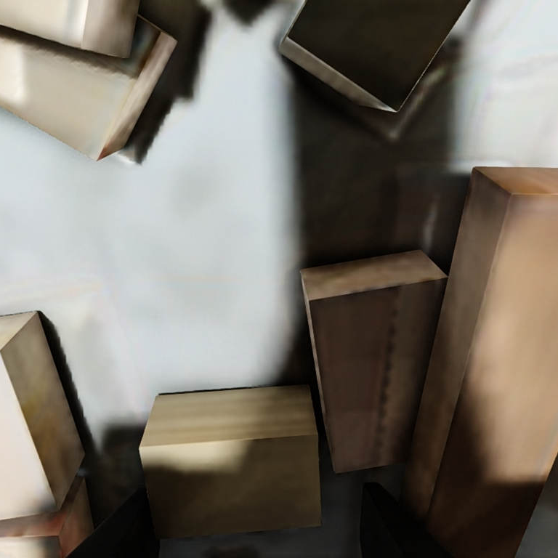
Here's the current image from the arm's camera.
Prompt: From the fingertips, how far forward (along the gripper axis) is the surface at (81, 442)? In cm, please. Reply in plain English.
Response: 0.6 cm or so.

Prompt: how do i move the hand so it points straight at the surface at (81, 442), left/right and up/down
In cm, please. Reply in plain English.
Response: Move 3.5 cm left and 1.2 cm up to align with the surface at (81, 442).

